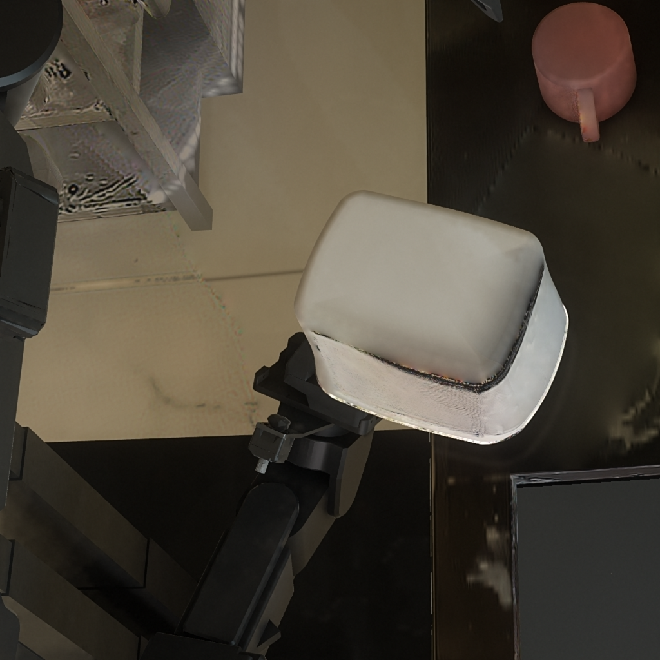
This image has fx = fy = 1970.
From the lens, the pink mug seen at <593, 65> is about 1.51 metres away.
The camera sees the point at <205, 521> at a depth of 2.22 metres.
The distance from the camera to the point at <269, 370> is 1.57 metres.
